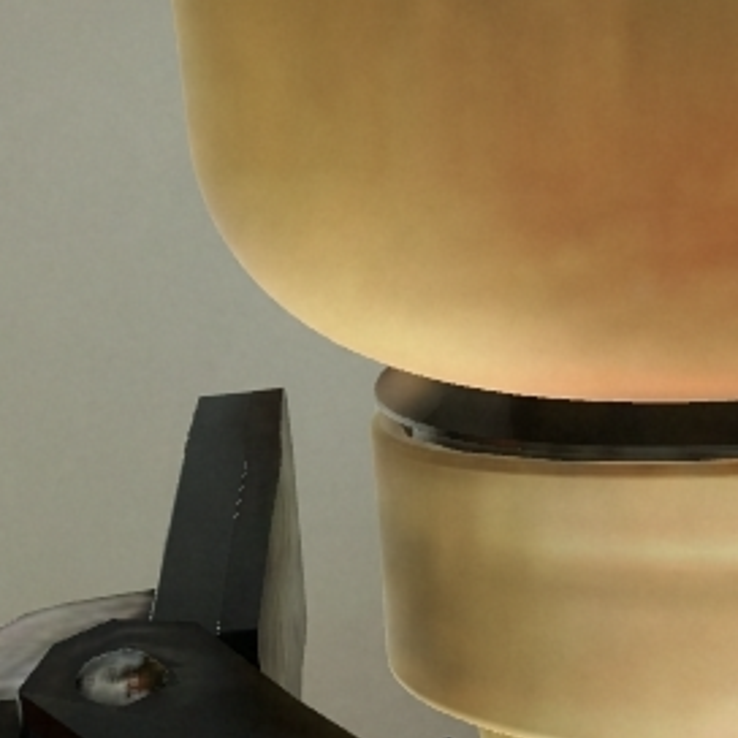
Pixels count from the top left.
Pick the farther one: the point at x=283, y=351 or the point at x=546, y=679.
The point at x=283, y=351
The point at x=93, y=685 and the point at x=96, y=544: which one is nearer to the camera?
The point at x=93, y=685
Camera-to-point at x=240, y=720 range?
4.2 inches
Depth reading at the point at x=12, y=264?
36.3 inches
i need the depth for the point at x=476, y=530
5.7 inches
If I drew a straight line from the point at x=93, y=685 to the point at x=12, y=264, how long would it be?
32.5 inches
